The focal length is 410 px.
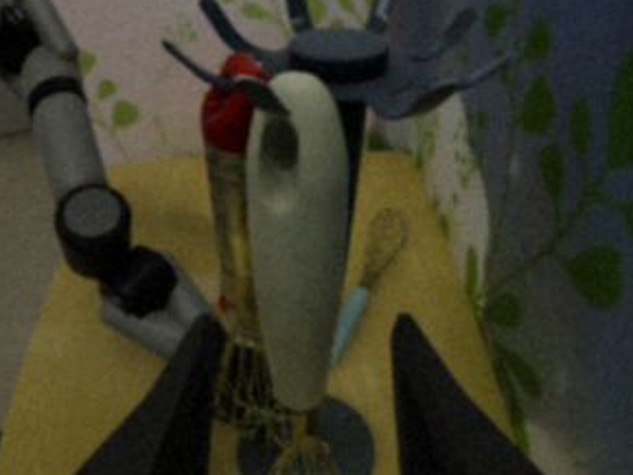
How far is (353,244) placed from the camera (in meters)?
0.607

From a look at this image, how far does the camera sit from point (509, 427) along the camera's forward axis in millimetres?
405

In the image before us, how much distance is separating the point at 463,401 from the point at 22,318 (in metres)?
1.703

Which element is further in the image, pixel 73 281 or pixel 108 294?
pixel 73 281

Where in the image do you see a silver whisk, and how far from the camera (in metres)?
(224, 169), 0.108 metres

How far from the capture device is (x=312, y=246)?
0.318 ft

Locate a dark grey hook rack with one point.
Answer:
[373,66]

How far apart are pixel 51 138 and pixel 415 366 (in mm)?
355

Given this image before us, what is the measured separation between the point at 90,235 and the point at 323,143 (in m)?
0.257

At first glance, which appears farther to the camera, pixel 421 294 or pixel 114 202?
pixel 421 294

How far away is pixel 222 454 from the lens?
38.5cm

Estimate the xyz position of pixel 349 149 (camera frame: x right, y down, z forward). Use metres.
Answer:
(0.010, -0.025, 0.119)

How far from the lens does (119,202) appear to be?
30.4cm

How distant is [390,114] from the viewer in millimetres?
84

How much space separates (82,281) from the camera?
0.537 m

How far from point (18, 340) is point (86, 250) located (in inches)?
54.47

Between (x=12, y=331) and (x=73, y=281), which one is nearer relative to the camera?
(x=73, y=281)

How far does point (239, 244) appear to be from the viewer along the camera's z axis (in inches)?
4.99

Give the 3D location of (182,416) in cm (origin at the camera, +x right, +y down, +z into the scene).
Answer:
(-2.9, 4.0, 8.2)
